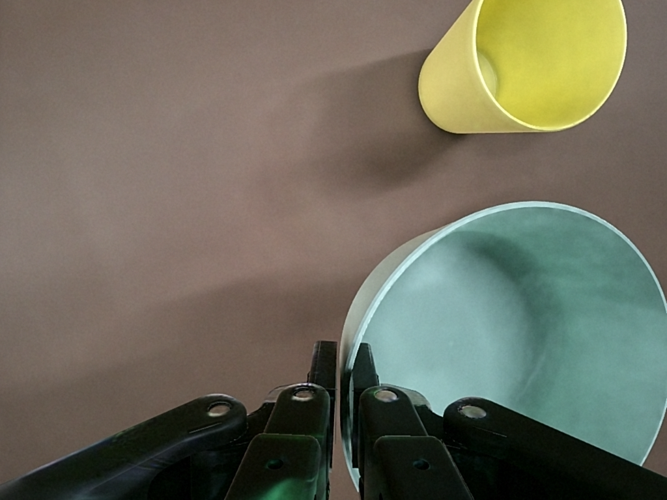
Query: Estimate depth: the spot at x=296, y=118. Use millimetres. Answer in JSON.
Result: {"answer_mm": 242}
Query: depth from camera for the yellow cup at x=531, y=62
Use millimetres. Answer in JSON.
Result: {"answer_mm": 232}
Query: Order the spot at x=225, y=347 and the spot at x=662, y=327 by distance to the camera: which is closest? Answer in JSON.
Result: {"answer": "spot at x=662, y=327"}
